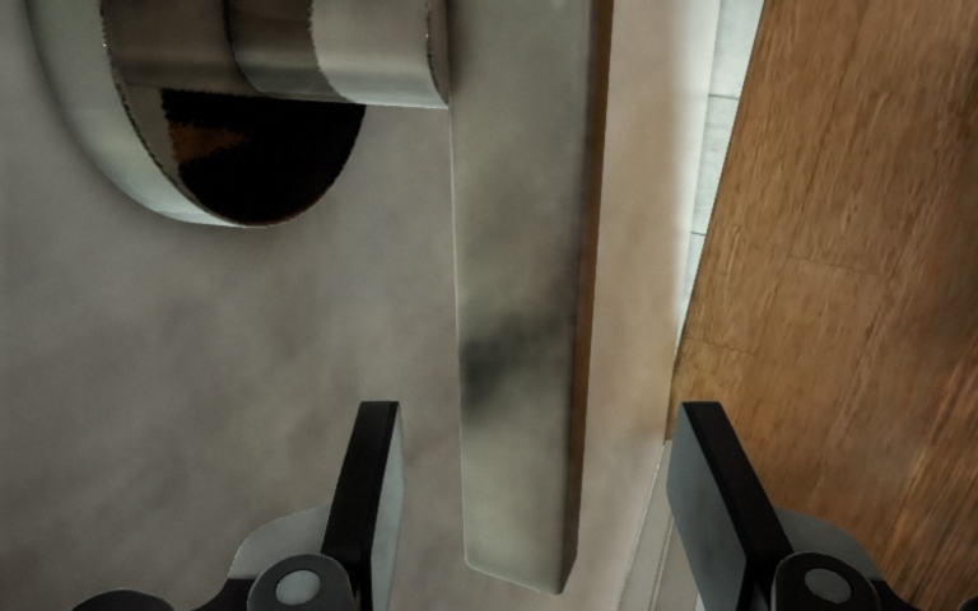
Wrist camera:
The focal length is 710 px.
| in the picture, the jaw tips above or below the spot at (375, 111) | below |
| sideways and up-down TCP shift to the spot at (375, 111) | 4 centimetres left / 5 centimetres up |
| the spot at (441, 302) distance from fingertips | 10 centimetres |
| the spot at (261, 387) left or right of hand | left |
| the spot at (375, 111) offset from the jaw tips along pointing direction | 7 centimetres |
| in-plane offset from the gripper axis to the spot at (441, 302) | 2 centimetres left / 2 centimetres down |
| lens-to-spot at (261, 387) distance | 15 centimetres |
